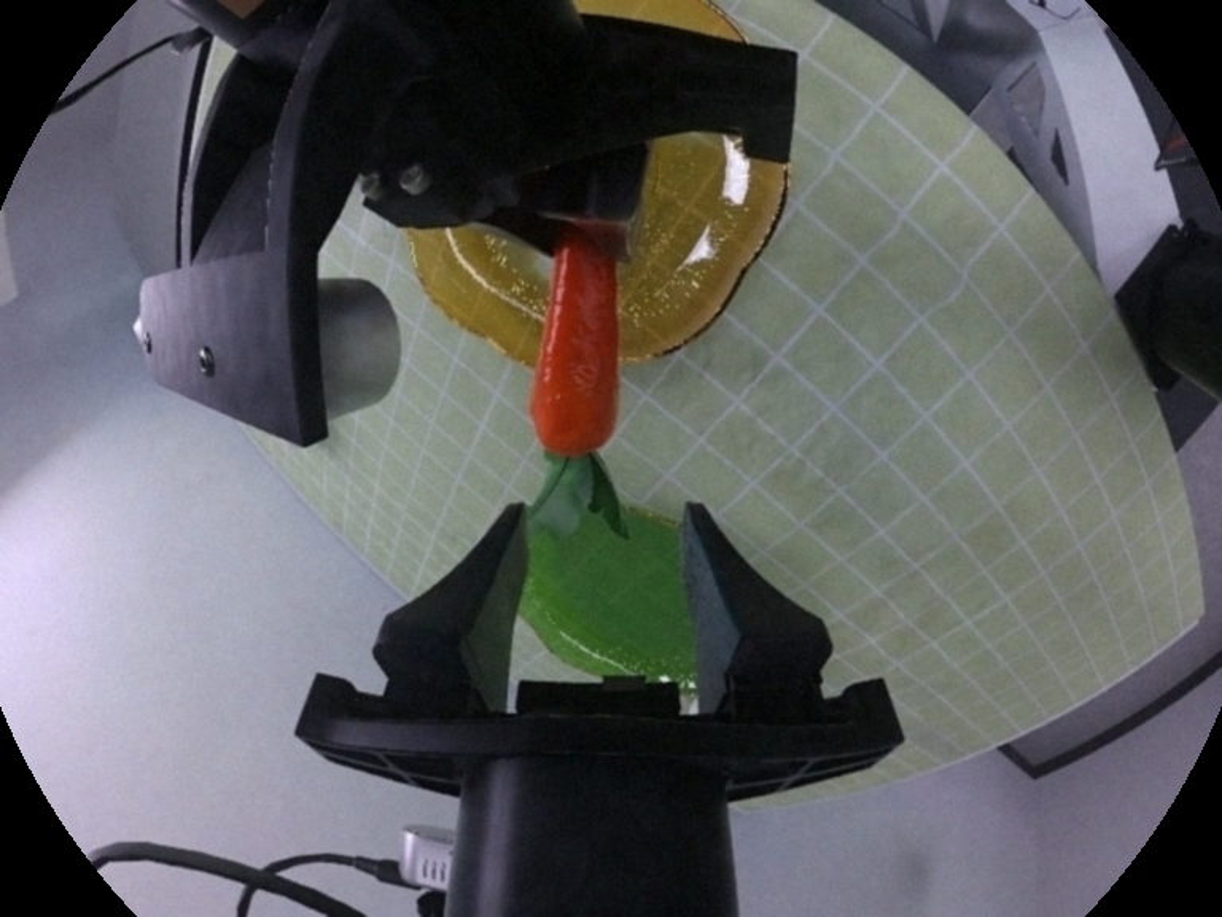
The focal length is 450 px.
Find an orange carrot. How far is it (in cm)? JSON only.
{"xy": [584, 382], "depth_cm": 17.2}
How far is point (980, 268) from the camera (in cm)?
17.8
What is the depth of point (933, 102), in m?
0.142
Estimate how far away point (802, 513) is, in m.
0.299
